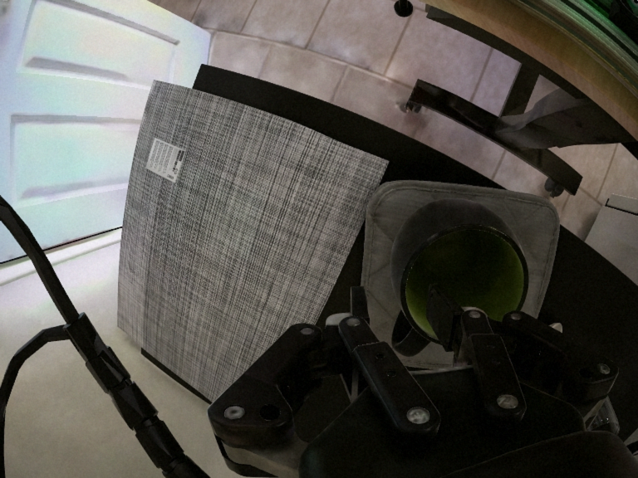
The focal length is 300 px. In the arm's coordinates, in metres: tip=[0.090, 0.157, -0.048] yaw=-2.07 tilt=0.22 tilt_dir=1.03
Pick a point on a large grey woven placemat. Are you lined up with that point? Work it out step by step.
Large grey woven placemat: at (238, 202)
Where the gripper would land: (397, 277)
Gap right in the image ≈ -0.179 m
Gap up in the image ≈ 0.037 m
Image right, in the arm's axes = (cos(yaw), sin(yaw)) = (cos(-2.07), sin(-2.07)) = (-0.479, -0.878)
Image up, in the arm's axes = (-sin(yaw), cos(yaw)) = (0.878, -0.479)
Move = gap right × image right + gap up × image up = -0.179 × (-0.479, -0.878) + 0.037 × (0.878, -0.479) = (0.118, 0.139) m
Goal = tip + move = (0.090, 0.157) + (0.118, 0.139) = (0.208, 0.296) m
Length of the move = √(0.118² + 0.139²) = 0.182 m
Lined up (within 0.02 m)? 0.182 ≥ 0.02, so no
